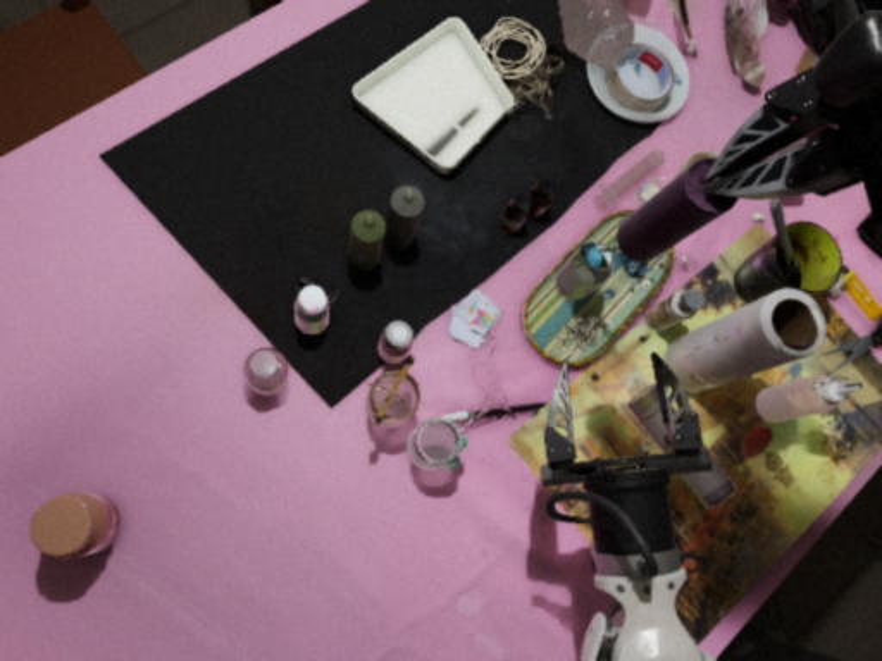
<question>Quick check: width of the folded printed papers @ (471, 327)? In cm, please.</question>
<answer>5.4 centimetres</answer>
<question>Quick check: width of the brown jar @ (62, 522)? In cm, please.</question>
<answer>5.9 centimetres</answer>
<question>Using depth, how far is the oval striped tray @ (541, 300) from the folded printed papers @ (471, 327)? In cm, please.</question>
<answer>9.6 centimetres</answer>
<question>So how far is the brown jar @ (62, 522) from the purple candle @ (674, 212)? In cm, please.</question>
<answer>58.5 centimetres</answer>
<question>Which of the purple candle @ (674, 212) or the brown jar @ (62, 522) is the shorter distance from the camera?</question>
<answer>the purple candle</answer>
